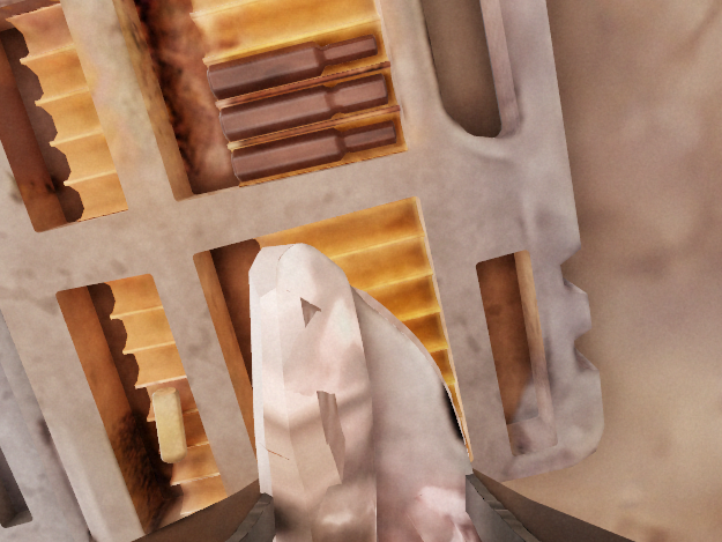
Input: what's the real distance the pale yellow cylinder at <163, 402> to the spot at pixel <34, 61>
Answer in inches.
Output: roughly 4.7in
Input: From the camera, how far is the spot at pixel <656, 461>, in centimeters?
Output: roughly 24.8cm
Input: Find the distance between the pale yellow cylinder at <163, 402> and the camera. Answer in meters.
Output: roughly 0.205m
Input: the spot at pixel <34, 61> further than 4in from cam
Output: yes
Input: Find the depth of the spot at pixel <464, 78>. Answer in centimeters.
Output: roughly 21.1cm
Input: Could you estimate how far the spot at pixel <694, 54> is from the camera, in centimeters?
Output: roughly 21.0cm
